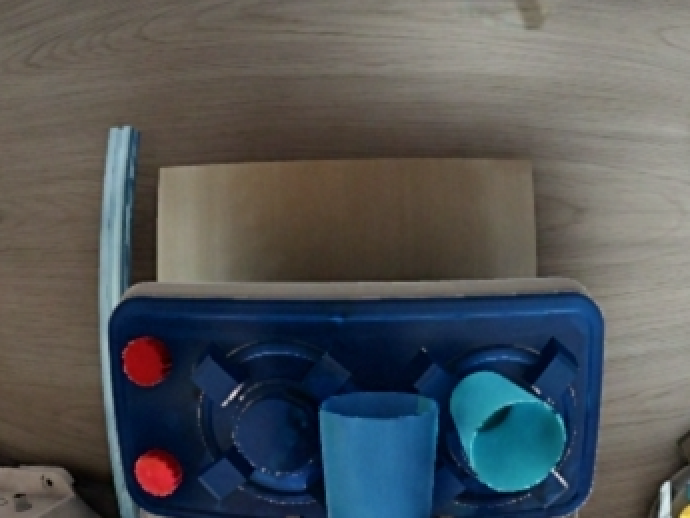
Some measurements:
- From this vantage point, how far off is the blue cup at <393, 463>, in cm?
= 14.4
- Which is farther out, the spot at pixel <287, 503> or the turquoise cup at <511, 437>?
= spot at pixel <287, 503>
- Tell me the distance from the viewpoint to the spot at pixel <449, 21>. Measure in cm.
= 31.2
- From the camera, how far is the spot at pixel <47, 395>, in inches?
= 12.9
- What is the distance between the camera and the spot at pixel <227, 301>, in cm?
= 20.0
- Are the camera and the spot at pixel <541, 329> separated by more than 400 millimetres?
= No
